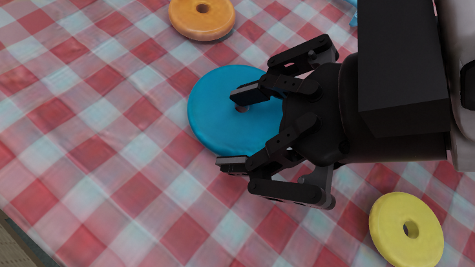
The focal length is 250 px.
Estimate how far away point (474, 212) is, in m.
0.28
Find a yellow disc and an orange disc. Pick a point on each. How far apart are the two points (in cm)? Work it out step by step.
Yellow disc: at (384, 209), depth ≈ 24.7 cm
Orange disc: at (211, 21), depth ≈ 31.3 cm
Difference in the image plane ≈ 28.8 cm
Depth difference = 31.3 − 24.7 = 6.6 cm
Straight-line distance = √(difference in the image plane² + depth difference²) = √(28.8² + 6.6²) = 29.5 cm
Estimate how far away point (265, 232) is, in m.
0.24
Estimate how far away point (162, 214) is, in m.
0.23
